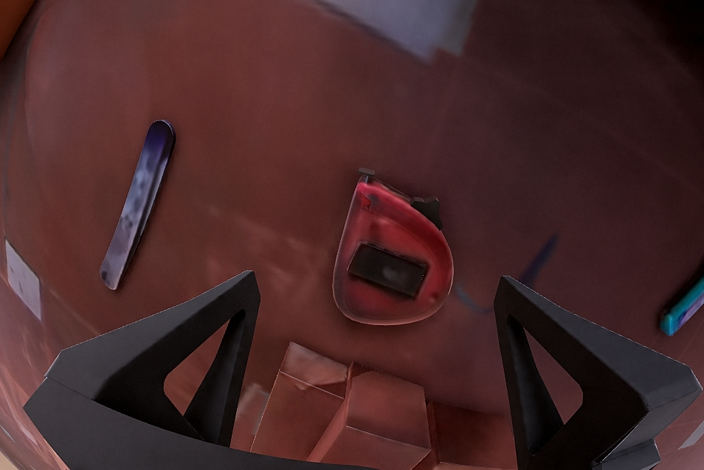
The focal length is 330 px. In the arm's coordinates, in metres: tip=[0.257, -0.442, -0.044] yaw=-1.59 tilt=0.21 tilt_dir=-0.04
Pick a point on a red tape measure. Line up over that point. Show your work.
Red tape measure: at (380, 254)
Spot straight below the gripper: (378, 258)
Gap right in the image: about 0.001 m
Gap up in the image: about 0.001 m
Image right, in the arm's axes = (cos(yaw), sin(yaw)) = (cos(-1.59), sin(-1.59)) = (-0.019, -1.000)
Image up, in the arm's axes = (-sin(yaw), cos(yaw)) = (1.000, -0.019)
Move = gap right * image right + gap up * image up = 0.001 * (-0.019, -1.000) + 0.001 * (1.000, -0.019) = (0.001, -0.001) m
Goal = tip + move = (0.257, -0.442) + (0.001, -0.001) = (0.258, -0.443) m
Distance to move = sqrt(0.001^2 + (-0.001)^2) = 0.001 m
Lined up to begin with (within 0.02 m)? 0.001 < 0.02, so yes
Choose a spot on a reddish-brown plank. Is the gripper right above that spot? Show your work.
Reddish-brown plank: at (317, 381)
Spot straight below the gripper: (378, 258)
Gap right in the image: about -0.034 m
Gap up in the image: about -0.085 m
Image right, in the arm's axes = (cos(yaw), sin(yaw)) = (cos(-1.59), sin(-1.59)) = (-0.019, -1.000)
Image up, in the arm's axes = (-sin(yaw), cos(yaw)) = (1.000, -0.019)
Move = gap right * image right + gap up * image up = -0.034 * (-0.019, -1.000) + (-0.085) * (1.000, -0.019) = (-0.084, 0.036) m
Goal = tip + move = (0.257, -0.442) + (-0.084, 0.036) = (0.173, -0.406) m
Distance to move = sqrt((-0.084)^2 + 0.036^2) = 0.091 m
Lined up (within 0.02 m)? 0.091 >= 0.02, so no
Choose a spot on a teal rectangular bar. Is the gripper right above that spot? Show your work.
Teal rectangular bar: at (685, 295)
Spot straight below the gripper: (378, 258)
Gap right in the image: about 0.242 m
Gap up in the image: about -0.051 m
Image right, in the arm's axes = (cos(yaw), sin(yaw)) = (cos(-1.59), sin(-1.59)) = (-0.019, -1.000)
Image up, in the arm's axes = (-sin(yaw), cos(yaw)) = (1.000, -0.019)
Move = gap right * image right + gap up * image up = 0.242 * (-0.019, -1.000) + (-0.051) * (1.000, -0.019) = (-0.056, -0.241) m
Goal = tip + move = (0.257, -0.442) + (-0.056, -0.241) = (0.201, -0.683) m
Distance to move = sqrt((-0.056)^2 + (-0.241)^2) = 0.247 m
Lined up (within 0.02 m)? 0.247 >= 0.02, so no
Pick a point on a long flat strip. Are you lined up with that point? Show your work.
Long flat strip: at (139, 208)
Spot straight below the gripper: (378, 258)
Gap right in the image: about -0.148 m
Gap up in the image: about 0.012 m
Image right, in the arm's axes = (cos(yaw), sin(yaw)) = (cos(-1.59), sin(-1.59)) = (-0.019, -1.000)
Image up, in the arm's axes = (-sin(yaw), cos(yaw)) = (1.000, -0.019)
Move = gap right * image right + gap up * image up = -0.148 * (-0.019, -1.000) + 0.012 * (1.000, -0.019) = (0.015, 0.148) m
Goal = tip + move = (0.257, -0.442) + (0.015, 0.148) = (0.272, -0.294) m
Distance to move = sqrt(0.015^2 + 0.148^2) = 0.149 m
Lined up (within 0.02 m)? 0.149 >= 0.02, so no
